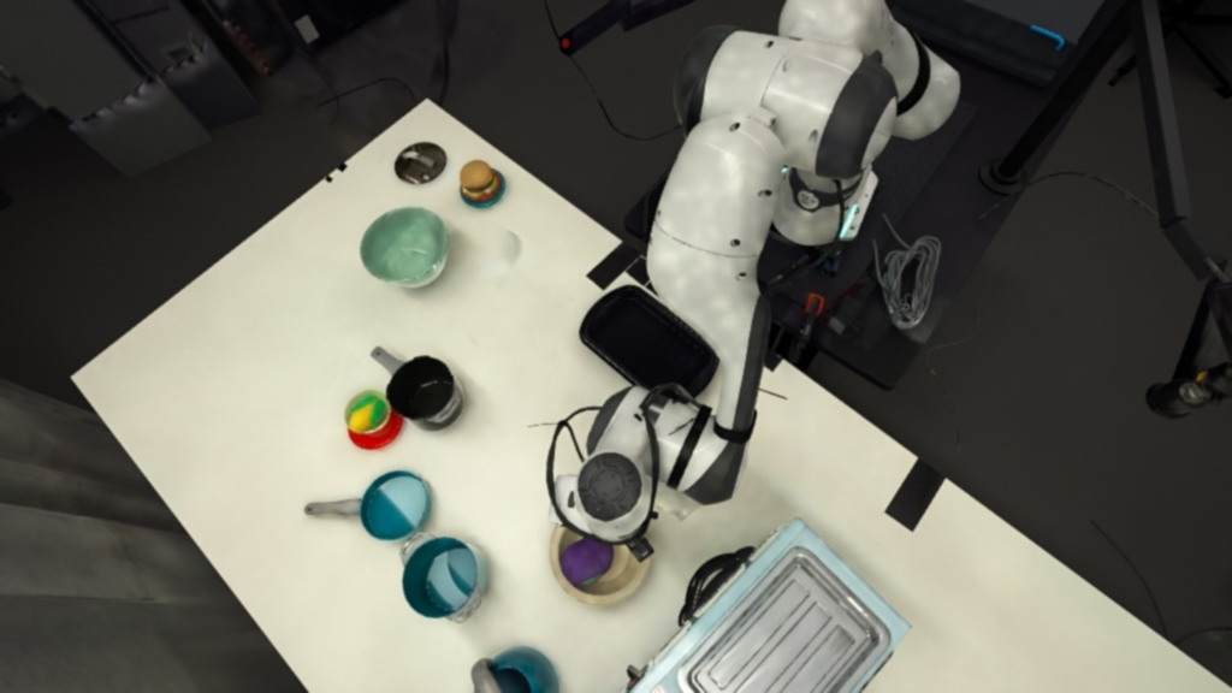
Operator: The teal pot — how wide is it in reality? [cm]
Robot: Width-wise, the teal pot comes in at 12.7 cm.
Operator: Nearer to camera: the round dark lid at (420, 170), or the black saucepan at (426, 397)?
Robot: Of the round dark lid at (420, 170) and the black saucepan at (426, 397), nearest the camera position is the black saucepan.
